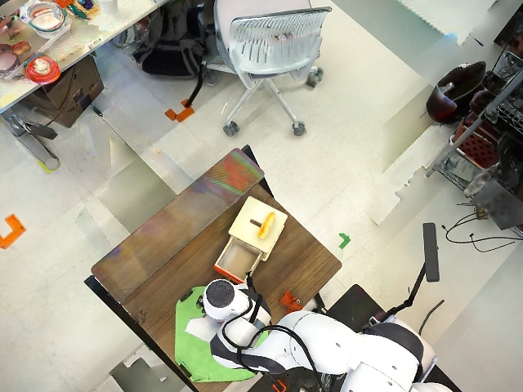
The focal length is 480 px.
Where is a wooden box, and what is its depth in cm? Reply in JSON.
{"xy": [244, 220], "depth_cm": 157.9}
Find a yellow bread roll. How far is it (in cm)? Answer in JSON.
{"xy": [260, 234], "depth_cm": 154.2}
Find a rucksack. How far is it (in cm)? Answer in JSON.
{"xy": [166, 57], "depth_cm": 264.0}
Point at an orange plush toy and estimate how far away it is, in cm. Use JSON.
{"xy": [287, 296], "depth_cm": 156.4}
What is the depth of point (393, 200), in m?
2.553
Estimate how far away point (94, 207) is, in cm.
240.1
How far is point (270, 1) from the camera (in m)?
2.325
